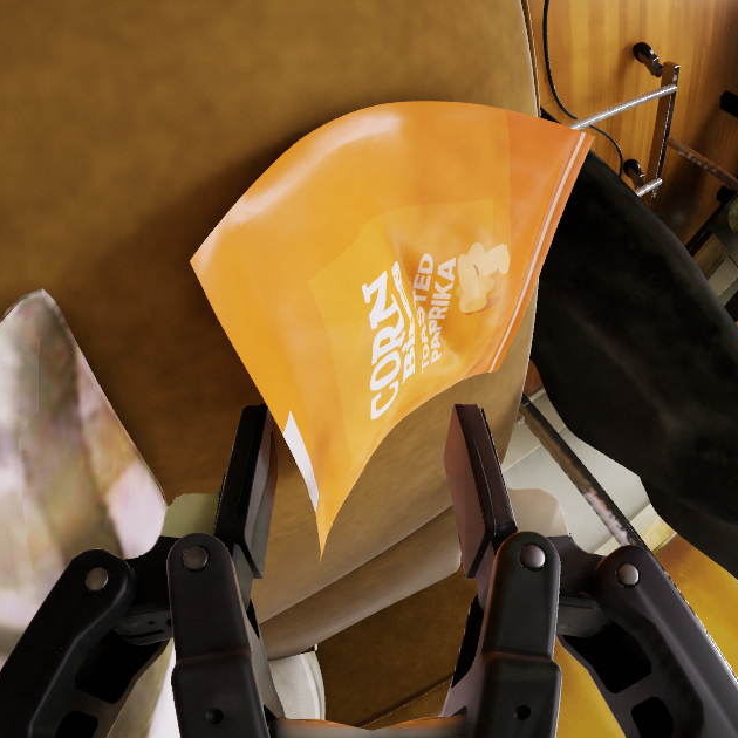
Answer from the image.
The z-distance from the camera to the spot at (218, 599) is 2.5 inches.
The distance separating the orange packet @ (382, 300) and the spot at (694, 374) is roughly 11.1 inches.
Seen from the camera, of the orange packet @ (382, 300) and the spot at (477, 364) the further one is the spot at (477, 364).
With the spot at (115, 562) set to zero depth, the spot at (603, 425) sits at 13.9 inches.
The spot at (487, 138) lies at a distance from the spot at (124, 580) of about 5.4 inches.
